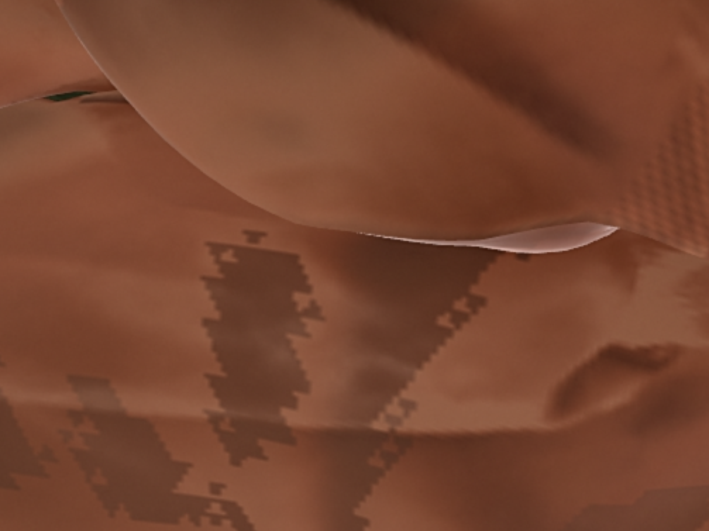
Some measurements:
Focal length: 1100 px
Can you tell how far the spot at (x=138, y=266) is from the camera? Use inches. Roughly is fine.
~11 in.

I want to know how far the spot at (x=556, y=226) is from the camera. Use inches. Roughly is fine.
~8 in.

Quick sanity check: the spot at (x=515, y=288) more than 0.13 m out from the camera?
Yes.

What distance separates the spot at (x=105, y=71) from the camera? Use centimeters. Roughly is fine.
~22 cm.

